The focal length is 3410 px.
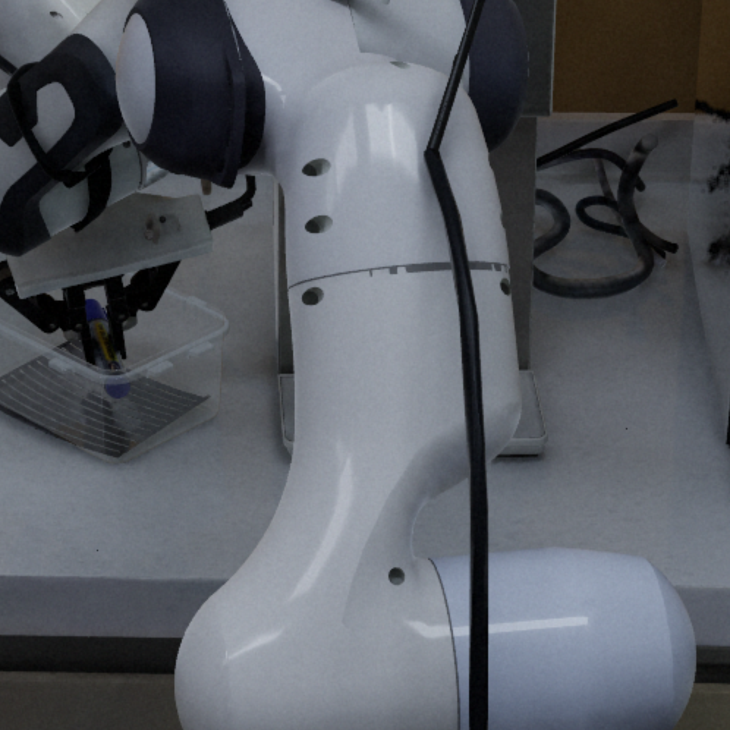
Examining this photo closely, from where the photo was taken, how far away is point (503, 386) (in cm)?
166.0

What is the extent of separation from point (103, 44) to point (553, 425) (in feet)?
1.930

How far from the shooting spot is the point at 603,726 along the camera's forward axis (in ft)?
5.405

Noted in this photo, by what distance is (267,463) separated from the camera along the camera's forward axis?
7.705 ft

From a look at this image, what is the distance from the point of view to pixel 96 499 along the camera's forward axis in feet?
7.562

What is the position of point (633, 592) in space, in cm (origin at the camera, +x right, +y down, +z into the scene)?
(13.0, 11.0, 165.6)

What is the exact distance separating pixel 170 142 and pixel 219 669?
11.00 inches

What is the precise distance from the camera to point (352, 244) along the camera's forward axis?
64.84 inches

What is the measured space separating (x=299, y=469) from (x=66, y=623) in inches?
24.01

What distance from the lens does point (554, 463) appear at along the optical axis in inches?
92.64

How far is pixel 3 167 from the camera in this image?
2.048m

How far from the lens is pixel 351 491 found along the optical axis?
5.361 ft

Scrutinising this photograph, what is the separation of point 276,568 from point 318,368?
100mm

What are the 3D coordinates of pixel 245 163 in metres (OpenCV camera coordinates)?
(-0.061, -0.103, 1.740)

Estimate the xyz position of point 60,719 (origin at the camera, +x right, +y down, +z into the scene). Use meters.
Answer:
(-0.204, 0.238, 2.288)

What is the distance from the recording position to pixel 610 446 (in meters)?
2.375
